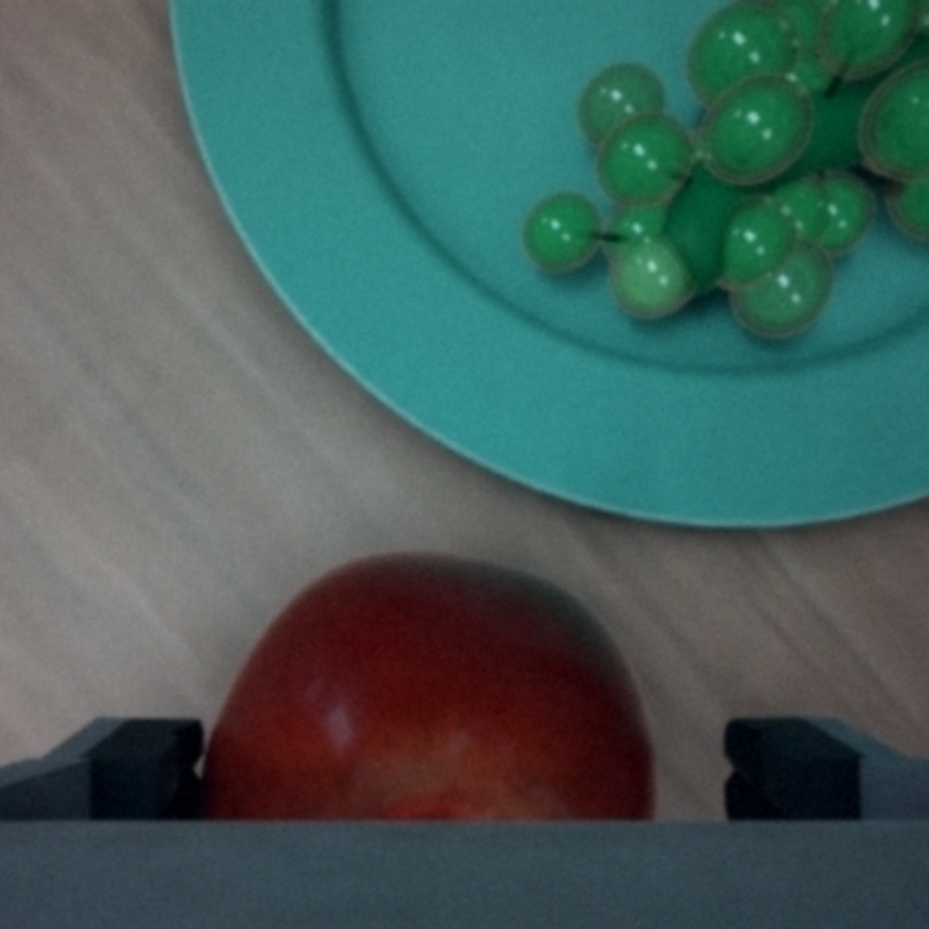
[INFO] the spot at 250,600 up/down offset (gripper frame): up by 1.6 cm
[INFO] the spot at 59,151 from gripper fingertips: 15.8 cm
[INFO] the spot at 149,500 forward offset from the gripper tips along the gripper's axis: 5.0 cm
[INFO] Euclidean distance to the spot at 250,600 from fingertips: 6.9 cm
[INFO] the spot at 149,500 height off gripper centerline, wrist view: up by 3.8 cm
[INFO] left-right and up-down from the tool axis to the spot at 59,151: left by 9.0 cm and up by 11.9 cm
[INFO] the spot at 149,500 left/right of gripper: left
